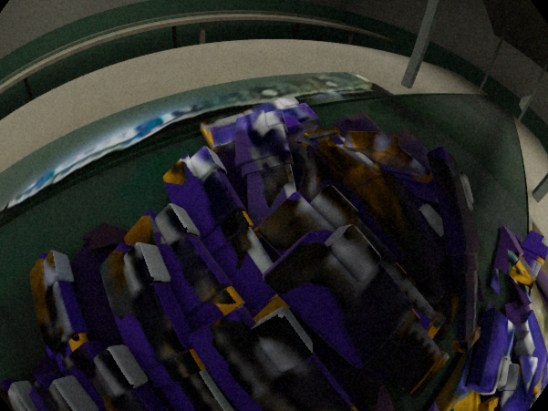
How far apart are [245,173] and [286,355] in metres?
0.124

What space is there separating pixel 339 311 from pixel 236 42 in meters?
0.723

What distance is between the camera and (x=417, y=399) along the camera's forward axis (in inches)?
3.59

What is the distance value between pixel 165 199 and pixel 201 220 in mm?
59

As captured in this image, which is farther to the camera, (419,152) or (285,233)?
(419,152)

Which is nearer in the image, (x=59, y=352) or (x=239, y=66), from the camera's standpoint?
(x=59, y=352)

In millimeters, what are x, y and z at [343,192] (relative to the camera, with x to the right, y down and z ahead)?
(46, -8, 147)

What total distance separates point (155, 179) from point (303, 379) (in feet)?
0.619

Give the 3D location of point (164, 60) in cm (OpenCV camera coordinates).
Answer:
(-25.1, -33.4, 40.9)

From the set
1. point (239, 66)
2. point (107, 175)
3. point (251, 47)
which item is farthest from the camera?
point (251, 47)

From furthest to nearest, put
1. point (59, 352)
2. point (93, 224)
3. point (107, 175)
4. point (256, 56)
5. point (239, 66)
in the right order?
point (256, 56) > point (239, 66) > point (107, 175) > point (93, 224) > point (59, 352)

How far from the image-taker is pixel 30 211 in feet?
0.455

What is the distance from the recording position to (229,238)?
12.7 cm

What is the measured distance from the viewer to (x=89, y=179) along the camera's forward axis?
176 mm

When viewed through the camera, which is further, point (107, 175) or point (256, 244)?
point (107, 175)

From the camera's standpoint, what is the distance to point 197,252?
113 millimetres

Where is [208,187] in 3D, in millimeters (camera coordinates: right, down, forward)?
(-42, -12, 141)

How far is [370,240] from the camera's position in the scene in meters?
0.114

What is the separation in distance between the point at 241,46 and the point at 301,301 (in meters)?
0.655

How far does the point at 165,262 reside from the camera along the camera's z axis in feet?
0.377

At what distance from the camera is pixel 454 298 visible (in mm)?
127

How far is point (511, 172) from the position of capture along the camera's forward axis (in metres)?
0.331

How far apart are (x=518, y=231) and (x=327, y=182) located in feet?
1.151
